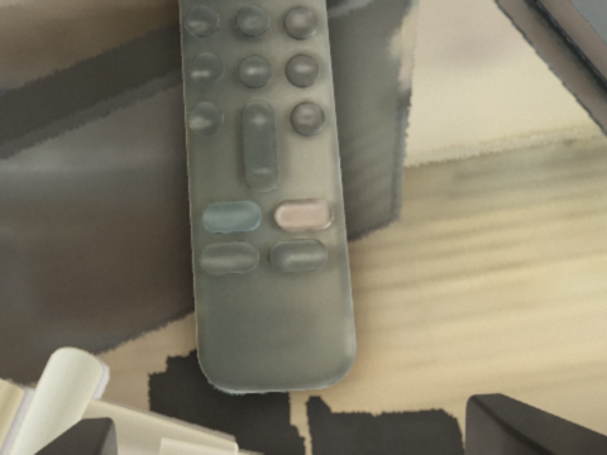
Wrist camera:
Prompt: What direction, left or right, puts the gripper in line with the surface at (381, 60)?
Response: right

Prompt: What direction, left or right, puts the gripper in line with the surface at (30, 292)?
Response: left

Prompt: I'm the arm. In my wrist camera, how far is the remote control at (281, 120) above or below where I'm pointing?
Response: 2.9 centimeters up

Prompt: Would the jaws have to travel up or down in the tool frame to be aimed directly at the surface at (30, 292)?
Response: down

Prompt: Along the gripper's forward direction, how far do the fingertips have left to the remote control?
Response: 9.4 centimeters

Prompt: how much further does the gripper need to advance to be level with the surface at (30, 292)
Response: 9.7 centimeters

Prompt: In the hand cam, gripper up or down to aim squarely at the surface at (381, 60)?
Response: up

